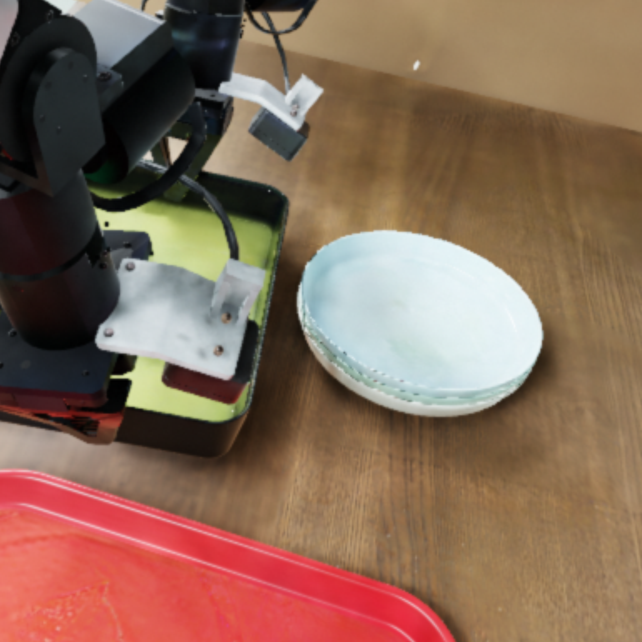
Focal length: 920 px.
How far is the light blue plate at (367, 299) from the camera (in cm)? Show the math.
Actual size ≈ 18.6 cm
Edges: (301, 275), (538, 354)
Size in the image = sqrt((538 - 301)^2 + (354 - 275)^2) = 250 px
Distance = focal length * actual size / size in the image = 920 * 18.6 / 250 = 68.4 cm
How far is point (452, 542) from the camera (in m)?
0.566
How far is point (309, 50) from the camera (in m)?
1.066
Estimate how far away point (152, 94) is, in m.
0.431
